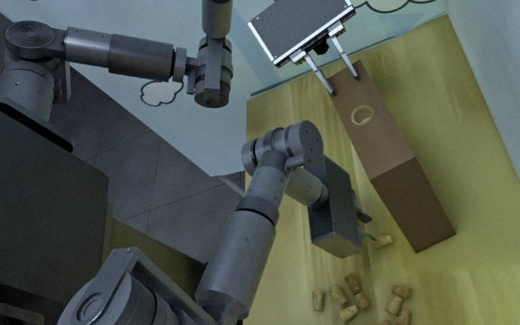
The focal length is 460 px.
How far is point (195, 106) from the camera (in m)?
1.373
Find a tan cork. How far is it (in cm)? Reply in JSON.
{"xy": [338, 292], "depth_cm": 84.7}
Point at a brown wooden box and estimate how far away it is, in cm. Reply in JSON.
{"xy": [359, 110], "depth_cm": 70.9}
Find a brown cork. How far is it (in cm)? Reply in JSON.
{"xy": [407, 294], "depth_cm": 77.7}
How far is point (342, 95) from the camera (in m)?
0.739
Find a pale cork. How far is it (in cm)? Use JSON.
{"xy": [353, 309], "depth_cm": 82.1}
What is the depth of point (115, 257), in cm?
38.3
